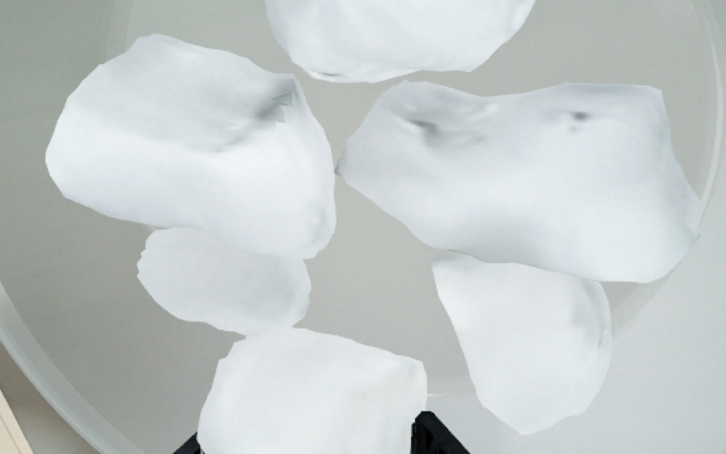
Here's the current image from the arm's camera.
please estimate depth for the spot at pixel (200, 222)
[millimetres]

About 135 mm.

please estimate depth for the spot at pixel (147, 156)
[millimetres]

About 121 mm.

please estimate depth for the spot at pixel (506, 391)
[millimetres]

About 149 mm.

